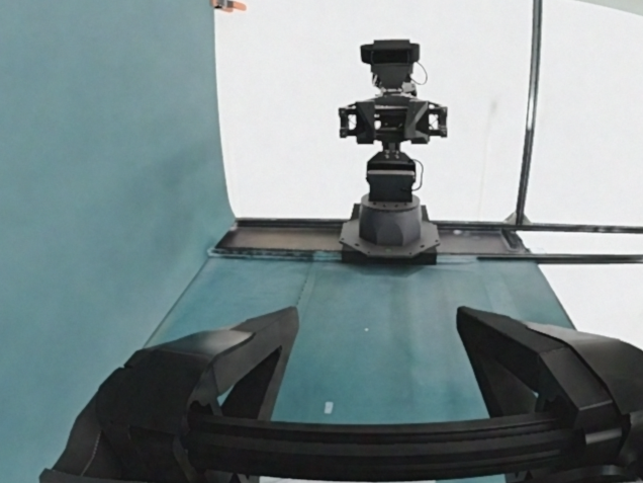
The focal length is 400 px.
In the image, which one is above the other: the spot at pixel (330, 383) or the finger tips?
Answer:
the finger tips
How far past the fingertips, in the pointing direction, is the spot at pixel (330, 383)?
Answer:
0.260 metres
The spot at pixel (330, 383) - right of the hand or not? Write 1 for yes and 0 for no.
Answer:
0
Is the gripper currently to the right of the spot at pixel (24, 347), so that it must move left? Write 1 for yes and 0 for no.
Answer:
1
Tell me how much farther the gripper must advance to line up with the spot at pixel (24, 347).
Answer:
0.099 metres
